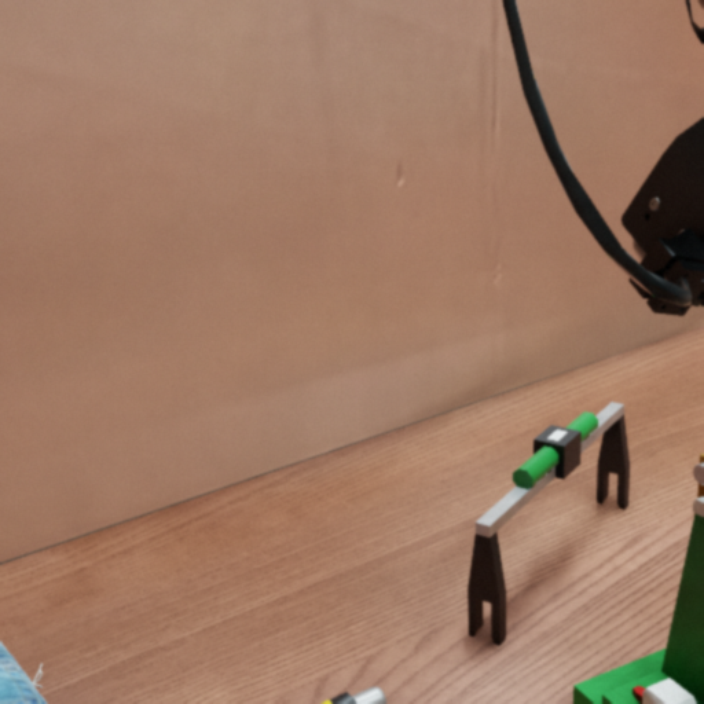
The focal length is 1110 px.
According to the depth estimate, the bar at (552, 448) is 71.8 centimetres from the camera.
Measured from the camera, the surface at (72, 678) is 67.5 centimetres away.
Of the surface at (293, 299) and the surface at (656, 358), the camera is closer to the surface at (293, 299).
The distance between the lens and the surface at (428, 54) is 89.6 centimetres.
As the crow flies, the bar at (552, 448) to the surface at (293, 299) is 26.6 centimetres.
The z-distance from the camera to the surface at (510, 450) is 93.5 centimetres.
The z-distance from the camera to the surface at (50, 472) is 80.9 centimetres.
